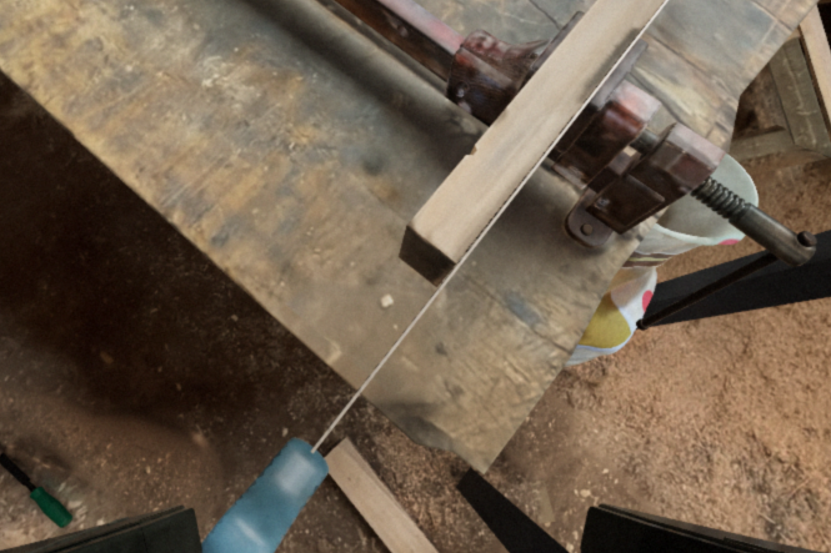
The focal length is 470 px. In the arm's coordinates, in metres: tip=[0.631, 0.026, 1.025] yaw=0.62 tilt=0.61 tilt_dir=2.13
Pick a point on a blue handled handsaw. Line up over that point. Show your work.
Blue handled handsaw: at (261, 529)
Where the gripper would land: (368, 385)
Offset right in the image ≈ -0.035 m
Offset up in the image ≈ -0.023 m
Image right, in the arm's axes = (cos(yaw), sin(yaw)) = (cos(0.62), sin(0.62)) = (0.814, 0.581)
Image up, in the arm's axes = (-sin(yaw), cos(yaw)) = (-0.581, 0.814)
Move = offset right * image right + offset up * image up = -0.035 * (0.814, 0.581) + (-0.023) * (-0.581, 0.814) = (-0.015, -0.039) m
New position = tip + move = (0.631, 0.026) + (-0.015, -0.039) = (0.616, -0.013) m
Distance to move = sqrt((-0.015)^2 + (-0.039)^2) = 0.042 m
Lined up to begin with (within 0.02 m)? 0.042 >= 0.02, so no
